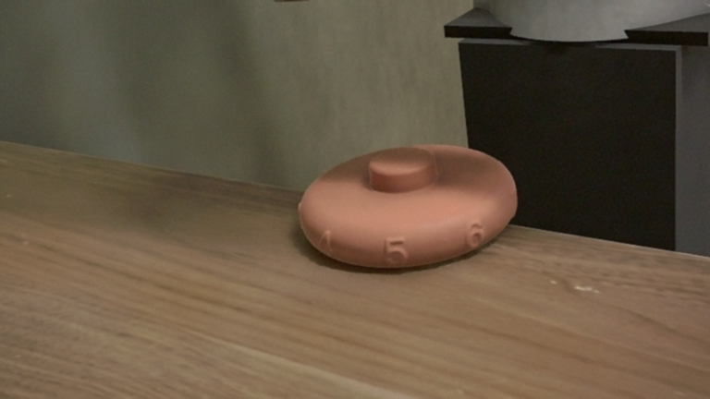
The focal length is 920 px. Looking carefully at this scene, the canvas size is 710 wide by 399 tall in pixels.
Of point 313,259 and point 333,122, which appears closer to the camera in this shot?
point 313,259

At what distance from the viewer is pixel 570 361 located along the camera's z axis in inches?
10.58

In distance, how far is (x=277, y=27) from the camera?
111.6 centimetres

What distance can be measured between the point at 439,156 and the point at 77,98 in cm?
60.6

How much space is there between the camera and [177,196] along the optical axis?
0.425 m

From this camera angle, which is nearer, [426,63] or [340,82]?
[340,82]

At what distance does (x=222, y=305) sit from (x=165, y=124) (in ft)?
2.265

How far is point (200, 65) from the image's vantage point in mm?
1020

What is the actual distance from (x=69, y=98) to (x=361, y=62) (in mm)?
481

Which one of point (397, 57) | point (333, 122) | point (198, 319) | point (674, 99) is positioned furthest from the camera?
point (397, 57)

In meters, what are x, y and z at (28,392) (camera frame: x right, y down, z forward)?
(-0.105, 0.062, 0.294)

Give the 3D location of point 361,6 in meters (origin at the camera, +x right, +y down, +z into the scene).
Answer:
(0.009, -0.262, 1.249)

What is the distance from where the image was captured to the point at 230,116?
1.069m

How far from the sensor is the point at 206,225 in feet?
1.283

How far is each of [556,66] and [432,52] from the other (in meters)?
0.854

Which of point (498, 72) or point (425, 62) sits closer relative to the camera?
point (498, 72)

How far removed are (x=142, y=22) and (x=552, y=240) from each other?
70.5cm

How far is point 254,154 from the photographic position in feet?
3.645

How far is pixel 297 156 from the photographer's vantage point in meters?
1.177

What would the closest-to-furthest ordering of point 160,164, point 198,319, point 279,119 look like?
1. point 198,319
2. point 160,164
3. point 279,119

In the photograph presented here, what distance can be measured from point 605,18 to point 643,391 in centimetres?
33.9

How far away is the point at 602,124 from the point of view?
0.565 metres

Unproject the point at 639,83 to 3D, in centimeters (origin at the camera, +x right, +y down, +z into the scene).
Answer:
(16.7, -6.8, 54.1)
